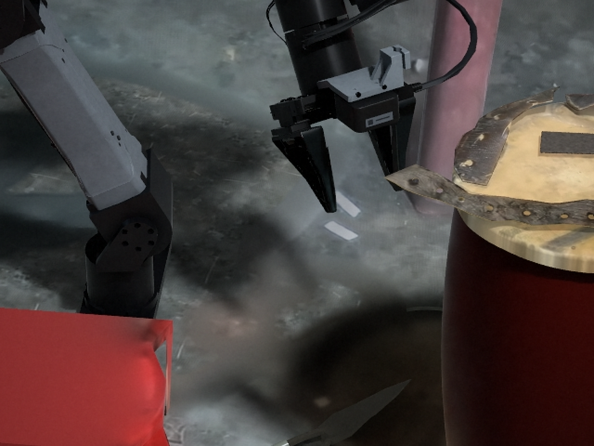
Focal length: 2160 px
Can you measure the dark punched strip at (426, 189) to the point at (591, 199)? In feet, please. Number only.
0.4
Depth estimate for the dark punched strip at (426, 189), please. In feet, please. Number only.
5.3
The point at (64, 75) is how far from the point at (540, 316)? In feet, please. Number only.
1.6
